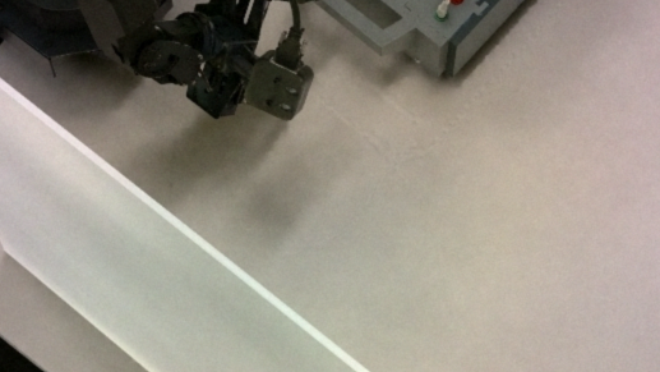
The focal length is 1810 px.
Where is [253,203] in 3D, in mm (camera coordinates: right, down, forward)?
(-73, 17, 1720)

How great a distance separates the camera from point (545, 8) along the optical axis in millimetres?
1787

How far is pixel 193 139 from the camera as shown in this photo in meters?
1.743

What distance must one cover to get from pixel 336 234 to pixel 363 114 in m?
0.125

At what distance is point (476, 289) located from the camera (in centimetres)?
169.0

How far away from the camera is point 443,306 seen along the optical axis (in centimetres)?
168.5

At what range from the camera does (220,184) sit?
1727 mm

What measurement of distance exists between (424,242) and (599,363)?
7.79 inches

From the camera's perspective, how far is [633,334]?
1.674m

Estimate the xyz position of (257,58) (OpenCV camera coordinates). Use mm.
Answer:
(-62, -109, 1539)

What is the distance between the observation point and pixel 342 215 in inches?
67.54

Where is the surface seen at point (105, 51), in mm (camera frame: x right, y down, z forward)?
(-187, -111, 1506)

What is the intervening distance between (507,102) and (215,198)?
298 mm

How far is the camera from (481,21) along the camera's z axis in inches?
66.90

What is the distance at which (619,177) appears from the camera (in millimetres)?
1727

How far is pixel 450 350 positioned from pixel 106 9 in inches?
18.70

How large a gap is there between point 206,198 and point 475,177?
258 millimetres

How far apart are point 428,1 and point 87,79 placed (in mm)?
342
